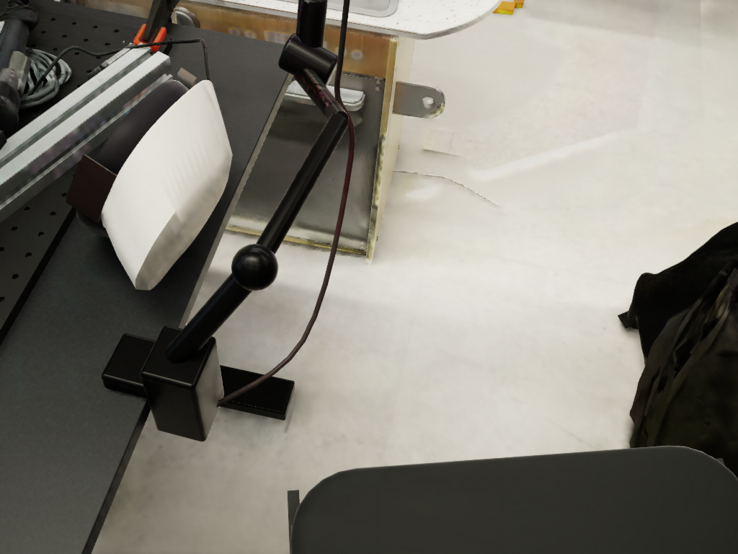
closer one (pixel (370,49), pixel (538,33)): pixel (370,49)
pixel (538,33) to pixel (370,49) straight line (metres): 1.1
more remote of pixel (32,220) and pixel (574,159): pixel (574,159)
3D dist pixel (32,220) to pixel (174,480) (metres): 0.7
nearer to lens (pixel (702,29) / pixel (174,480)): pixel (174,480)
